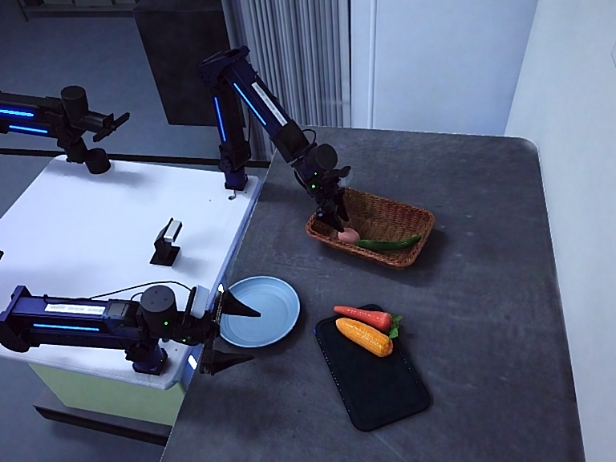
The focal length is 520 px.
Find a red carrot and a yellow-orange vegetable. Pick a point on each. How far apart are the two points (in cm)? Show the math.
Red carrot: at (384, 324), depth ≈ 111.5 cm
Yellow-orange vegetable: at (366, 336), depth ≈ 109.3 cm
Offset in the image plane ≈ 4.7 cm
Depth offset = 111.5 - 109.3 = 2.2 cm
Straight-line distance = sqrt(offset in the image plane^2 + depth offset^2) = sqrt(4.7^2 + 2.2^2) = 5.2 cm
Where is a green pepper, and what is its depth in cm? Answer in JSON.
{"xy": [387, 245], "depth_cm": 128.1}
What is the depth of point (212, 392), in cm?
108.4
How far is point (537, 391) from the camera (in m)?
1.031
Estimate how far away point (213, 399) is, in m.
1.074
